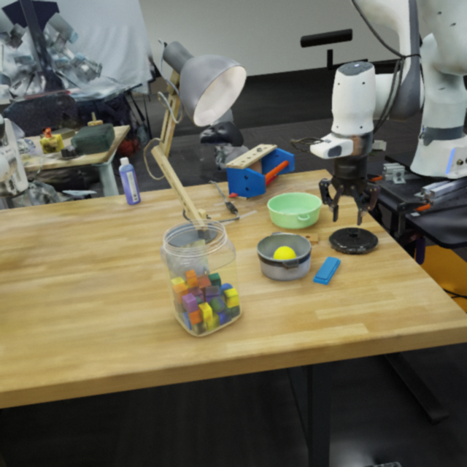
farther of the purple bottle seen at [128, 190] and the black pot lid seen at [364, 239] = the purple bottle
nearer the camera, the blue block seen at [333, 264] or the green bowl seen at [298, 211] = the blue block
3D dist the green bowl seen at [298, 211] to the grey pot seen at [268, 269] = 36 cm
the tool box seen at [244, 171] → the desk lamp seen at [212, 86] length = 42 cm
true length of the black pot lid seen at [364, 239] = 12 cm
